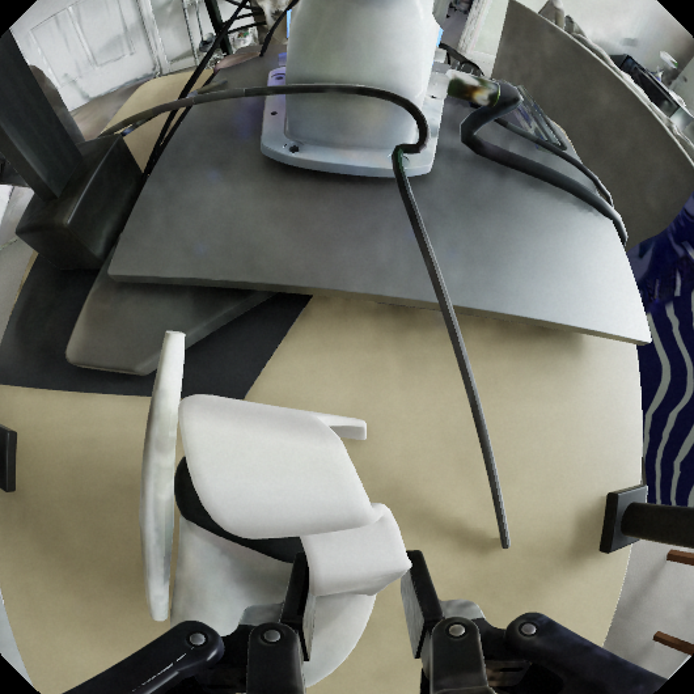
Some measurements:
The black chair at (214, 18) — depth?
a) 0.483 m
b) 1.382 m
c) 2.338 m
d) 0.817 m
a

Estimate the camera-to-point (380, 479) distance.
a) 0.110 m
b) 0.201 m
b

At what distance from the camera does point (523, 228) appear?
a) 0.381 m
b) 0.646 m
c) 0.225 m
c

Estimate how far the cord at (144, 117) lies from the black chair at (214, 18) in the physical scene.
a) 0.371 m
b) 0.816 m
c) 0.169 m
b

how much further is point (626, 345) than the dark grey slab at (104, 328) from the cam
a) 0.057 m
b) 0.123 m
a

